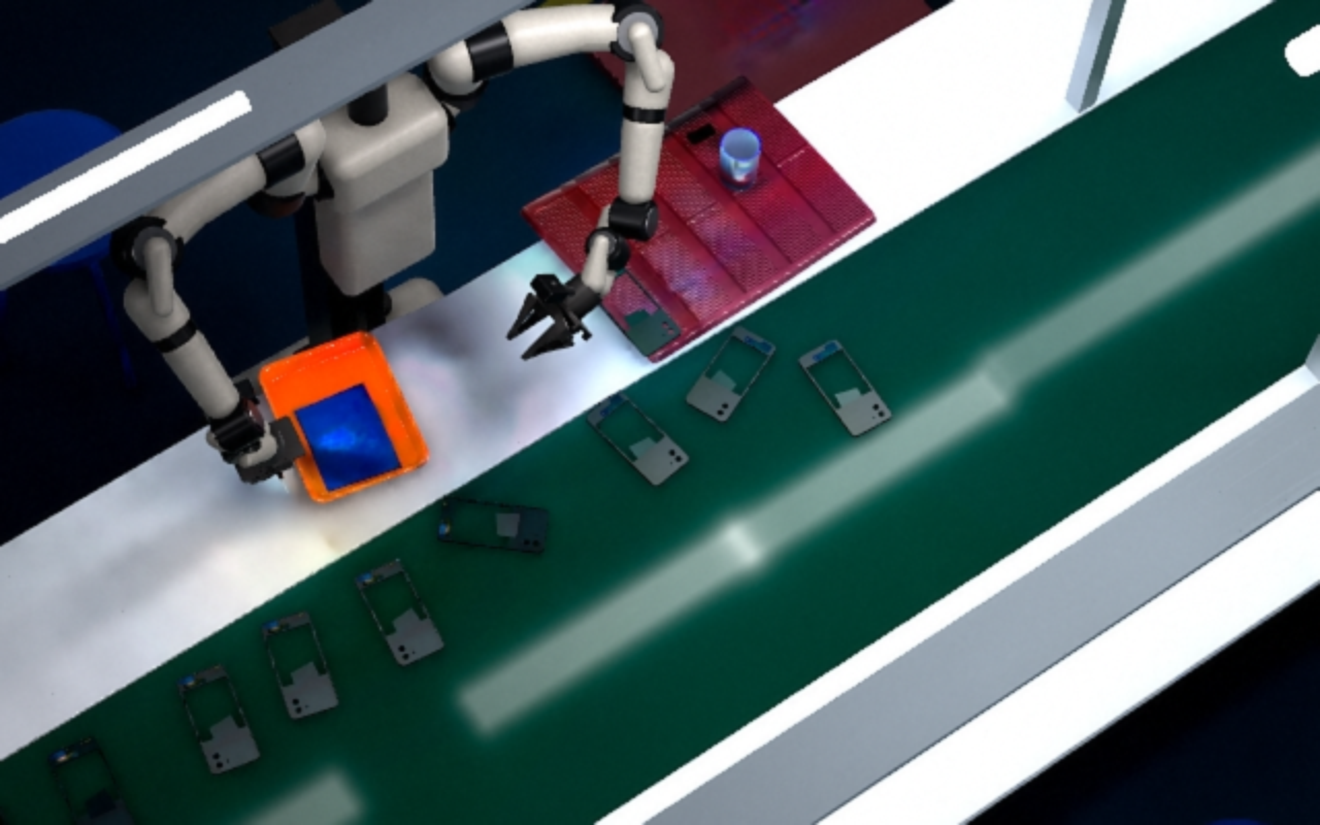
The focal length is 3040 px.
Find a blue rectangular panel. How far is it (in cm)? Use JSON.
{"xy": [335, 438], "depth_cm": 461.3}
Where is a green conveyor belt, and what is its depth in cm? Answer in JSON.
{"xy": [661, 619], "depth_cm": 450.3}
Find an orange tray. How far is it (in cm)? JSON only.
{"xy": [298, 384], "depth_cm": 465.6}
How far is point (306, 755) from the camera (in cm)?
437.7
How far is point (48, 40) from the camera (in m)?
5.844
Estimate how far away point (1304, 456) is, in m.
3.411
